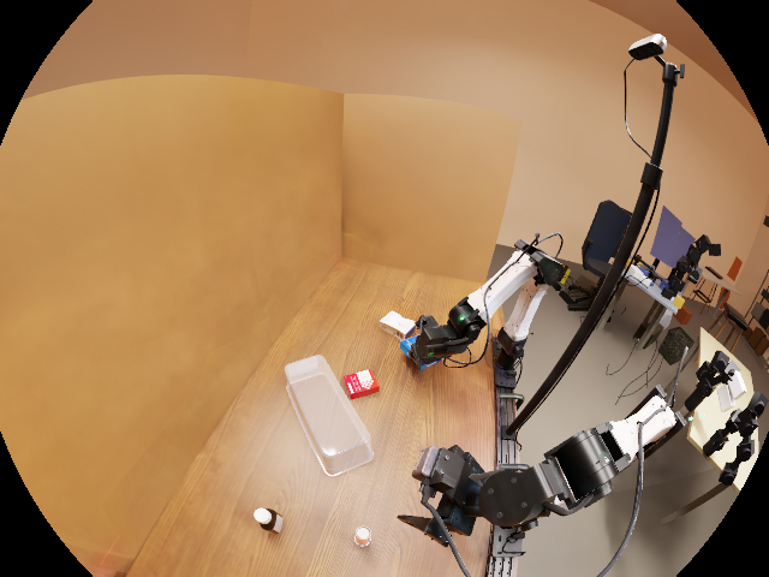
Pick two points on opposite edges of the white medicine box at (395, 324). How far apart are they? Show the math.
Physical size ≈ 11.8 cm
Edges: (383, 318), (413, 333)
Apparent size = √((413 - 383)² + (333 - 318)²) = 34 px
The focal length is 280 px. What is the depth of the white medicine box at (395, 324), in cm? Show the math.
Depth = focal length · physical size / apparent size = 280 · 11.8 / 34 = 97.2 cm
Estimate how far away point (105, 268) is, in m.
0.282
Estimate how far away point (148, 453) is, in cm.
36.6
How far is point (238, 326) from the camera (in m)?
0.684
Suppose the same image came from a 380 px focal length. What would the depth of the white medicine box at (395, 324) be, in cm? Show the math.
Depth = focal length · physical size / apparent size = 380 · 11.8 / 34 = 131.9 cm
